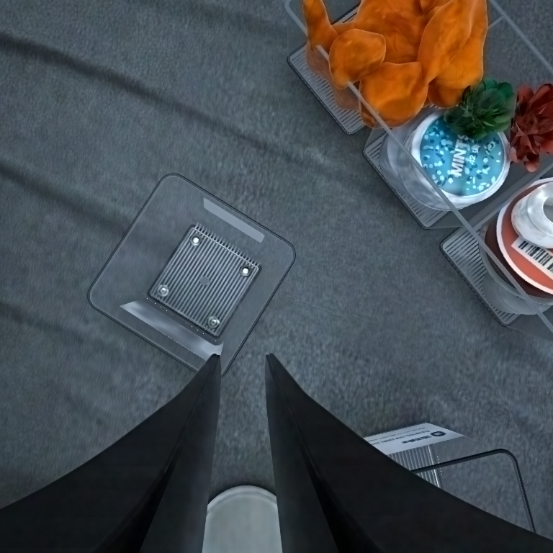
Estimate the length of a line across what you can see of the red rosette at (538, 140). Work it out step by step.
Physical span: about 6.9 cm
Opposite edges: (532, 172), (550, 83)
Span in the image = sqrt((550 - 532)^2 + (172 - 83)^2) = 91 px
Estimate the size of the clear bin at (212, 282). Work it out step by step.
Physical span: about 10.2 cm
Opposite edges: (149, 343), (234, 208)
Span in the image = sqrt((234 - 149)^2 + (343 - 208)^2) = 160 px
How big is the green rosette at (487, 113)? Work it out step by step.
Physical span: about 4.3 cm
Opposite edges: (463, 91), (505, 129)
Span in the image = sqrt((505 - 463)^2 + (129 - 91)^2) = 57 px
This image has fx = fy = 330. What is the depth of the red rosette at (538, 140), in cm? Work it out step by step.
Depth = focal length * physical span / span in the image = 330 * 6.9 / 91 = 25.0 cm
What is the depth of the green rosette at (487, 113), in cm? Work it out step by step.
Depth = focal length * physical span / span in the image = 330 * 4.3 / 57 = 24.9 cm
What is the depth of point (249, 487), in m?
0.272
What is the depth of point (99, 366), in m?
0.282
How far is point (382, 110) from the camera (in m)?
0.240
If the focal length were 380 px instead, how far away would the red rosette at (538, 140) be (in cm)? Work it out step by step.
Depth = focal length * physical span / span in the image = 380 * 6.9 / 91 = 28.8 cm
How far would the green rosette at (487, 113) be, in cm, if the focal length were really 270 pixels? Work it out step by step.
Depth = focal length * physical span / span in the image = 270 * 4.3 / 57 = 20.4 cm
